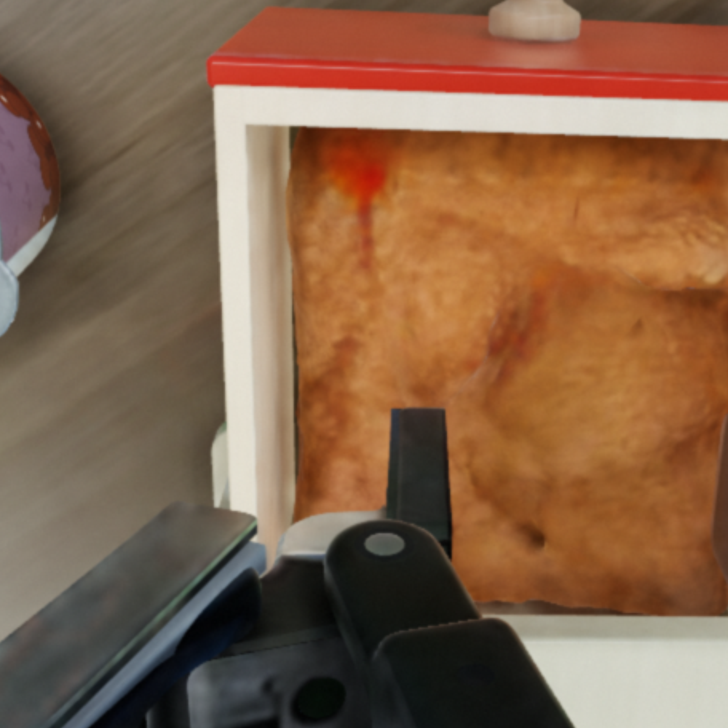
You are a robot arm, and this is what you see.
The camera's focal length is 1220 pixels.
**Question:** is the camera less than 700 mm away from the spot at pixel (181, 48)
**Answer:** yes

**Question:** Quick one: depth of the spot at pixel (245, 399), in mm?
**Answer:** 224 mm

**Question:** Estimate the camera's range to the spot at pixel (248, 685). [mm]
**Answer:** 118 mm

**Question:** How much more remote from the camera is the spot at pixel (573, 601) than the spot at pixel (90, 674), in mm?
**Answer:** 168 mm

**Question:** How distant is the spot at pixel (248, 685) from the spot at pixel (90, 674), in mm?
**Answer:** 25 mm

**Question:** The spot at pixel (425, 139) to the spot at pixel (181, 48), how far, in mm?
**Answer:** 86 mm

**Question:** So how far away from us is the spot at pixel (329, 419) in this picture, in mm?
**Answer:** 262 mm

**Question:** What distance separates the spot at pixel (425, 139) from the camera, in mm?
**Answer:** 241 mm

